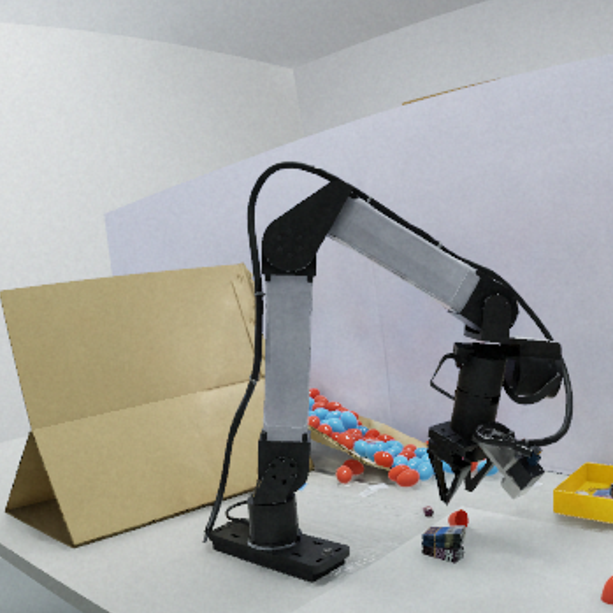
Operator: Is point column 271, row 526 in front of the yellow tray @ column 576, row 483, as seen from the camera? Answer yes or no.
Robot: Yes.
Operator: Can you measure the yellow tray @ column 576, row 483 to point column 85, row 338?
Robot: 80.4 cm.
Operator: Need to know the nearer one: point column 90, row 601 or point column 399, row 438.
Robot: Point column 90, row 601.
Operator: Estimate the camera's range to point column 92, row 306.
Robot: 98.8 cm.
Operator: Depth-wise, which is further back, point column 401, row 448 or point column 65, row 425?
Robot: Point column 401, row 448.
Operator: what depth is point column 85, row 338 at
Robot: 96.5 cm.
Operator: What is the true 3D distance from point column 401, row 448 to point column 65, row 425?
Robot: 60.5 cm.
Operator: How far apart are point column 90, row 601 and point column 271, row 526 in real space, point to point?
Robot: 24.1 cm.
